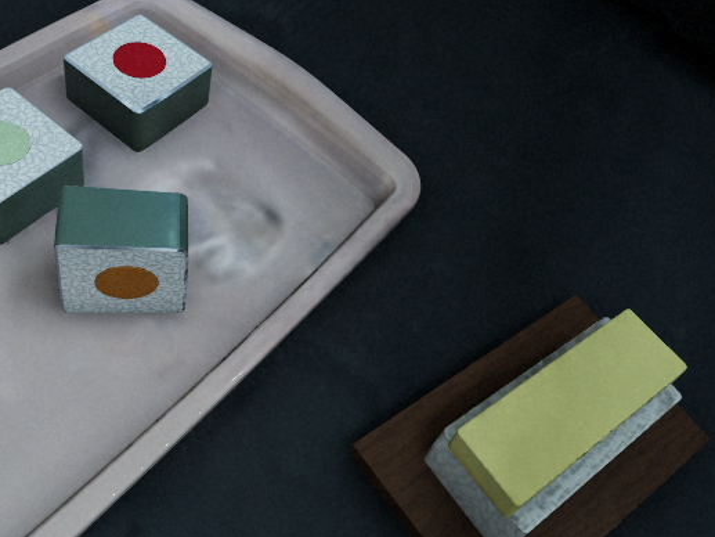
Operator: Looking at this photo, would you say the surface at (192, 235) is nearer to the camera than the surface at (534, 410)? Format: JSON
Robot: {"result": false}
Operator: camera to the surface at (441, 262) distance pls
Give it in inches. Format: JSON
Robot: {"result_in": 12.5}
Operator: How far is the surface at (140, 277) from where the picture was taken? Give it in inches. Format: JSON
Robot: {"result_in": 10.2}
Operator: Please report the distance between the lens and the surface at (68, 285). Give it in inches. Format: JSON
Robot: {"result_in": 10.2}
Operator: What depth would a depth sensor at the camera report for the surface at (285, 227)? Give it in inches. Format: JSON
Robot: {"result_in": 12.1}
